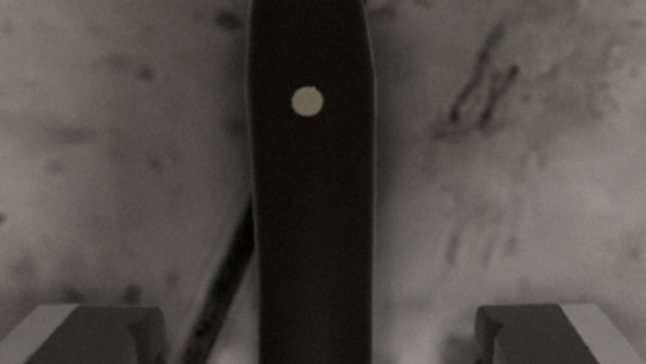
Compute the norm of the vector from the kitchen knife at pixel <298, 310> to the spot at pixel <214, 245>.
About 0.8 in.

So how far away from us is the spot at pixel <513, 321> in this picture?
Approximately 2.8 in.

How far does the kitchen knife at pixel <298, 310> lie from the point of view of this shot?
3.1 in from the camera.

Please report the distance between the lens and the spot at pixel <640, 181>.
3.6 in from the camera.

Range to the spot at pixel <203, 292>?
3.6 in, roughly.

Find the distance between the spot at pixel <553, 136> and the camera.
Roughly 3.7 in.

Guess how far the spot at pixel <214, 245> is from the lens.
3.7 in from the camera.

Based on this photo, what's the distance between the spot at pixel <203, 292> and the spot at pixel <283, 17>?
The distance is about 1.6 in.

